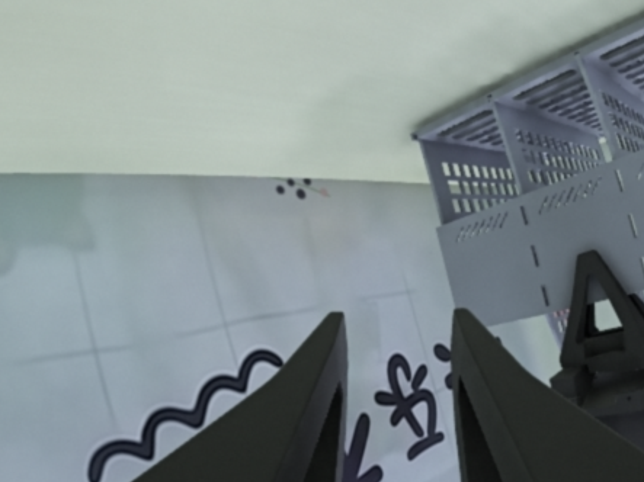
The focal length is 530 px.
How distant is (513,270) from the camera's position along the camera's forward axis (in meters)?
0.374

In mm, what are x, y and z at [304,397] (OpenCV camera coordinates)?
(-3, 22, 72)

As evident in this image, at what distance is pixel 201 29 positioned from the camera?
0.241 m

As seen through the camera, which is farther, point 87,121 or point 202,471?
point 87,121

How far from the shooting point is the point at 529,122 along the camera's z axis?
41.6 centimetres

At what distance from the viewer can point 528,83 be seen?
14.00 inches

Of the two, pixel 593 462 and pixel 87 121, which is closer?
pixel 593 462

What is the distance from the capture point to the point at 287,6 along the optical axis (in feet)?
0.779

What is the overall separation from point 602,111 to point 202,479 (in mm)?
357

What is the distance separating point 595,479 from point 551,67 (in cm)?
35.6

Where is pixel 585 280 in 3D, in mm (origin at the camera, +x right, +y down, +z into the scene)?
(176, 28, 323)

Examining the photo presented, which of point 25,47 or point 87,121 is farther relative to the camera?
point 87,121

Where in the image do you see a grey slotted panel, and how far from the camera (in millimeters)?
(429, 132), 429 millimeters

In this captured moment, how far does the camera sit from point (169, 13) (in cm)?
22.2

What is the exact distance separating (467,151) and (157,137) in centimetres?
28.7

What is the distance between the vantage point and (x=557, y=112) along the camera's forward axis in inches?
17.13

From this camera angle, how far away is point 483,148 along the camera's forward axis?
0.509 m

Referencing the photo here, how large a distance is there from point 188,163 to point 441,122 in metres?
0.209
